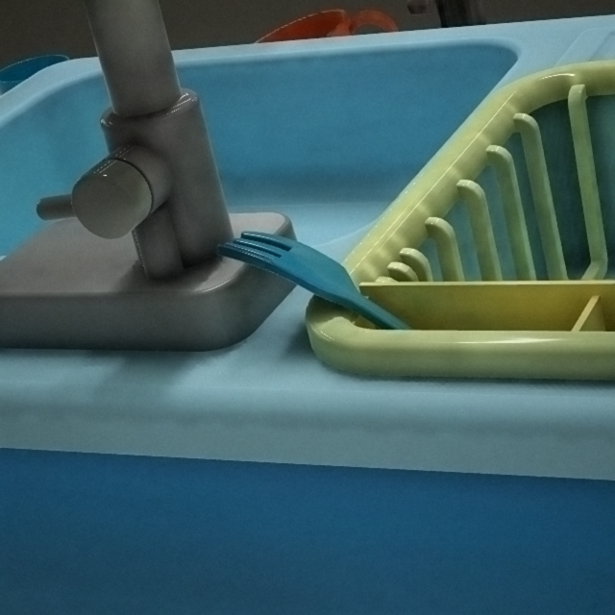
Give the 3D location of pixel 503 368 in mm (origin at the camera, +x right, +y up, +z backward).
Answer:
(43, -13, -366)

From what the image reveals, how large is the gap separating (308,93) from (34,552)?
23.6 cm

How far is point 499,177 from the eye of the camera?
48.6 cm

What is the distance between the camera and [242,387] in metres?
0.392

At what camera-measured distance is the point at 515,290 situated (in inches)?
15.42

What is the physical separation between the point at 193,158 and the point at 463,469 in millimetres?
107

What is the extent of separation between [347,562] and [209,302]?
0.075 m

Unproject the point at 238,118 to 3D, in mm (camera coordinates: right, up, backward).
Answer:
(-27, 74, -654)

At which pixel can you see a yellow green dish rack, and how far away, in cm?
(477, 335), 37.1 cm

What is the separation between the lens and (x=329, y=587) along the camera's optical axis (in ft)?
1.405

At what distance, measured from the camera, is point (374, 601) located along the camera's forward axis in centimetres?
42.5

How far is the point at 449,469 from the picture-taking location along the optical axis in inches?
14.55

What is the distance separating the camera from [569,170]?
0.533 m

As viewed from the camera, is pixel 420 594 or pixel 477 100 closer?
pixel 420 594

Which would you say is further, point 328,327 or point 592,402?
point 328,327

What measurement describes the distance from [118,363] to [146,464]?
2.8 cm

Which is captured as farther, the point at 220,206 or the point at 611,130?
the point at 611,130

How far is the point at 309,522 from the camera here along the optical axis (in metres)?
0.415

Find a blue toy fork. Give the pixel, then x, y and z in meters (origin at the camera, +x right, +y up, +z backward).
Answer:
[332,275], at (0.006, 0.008, -0.408)
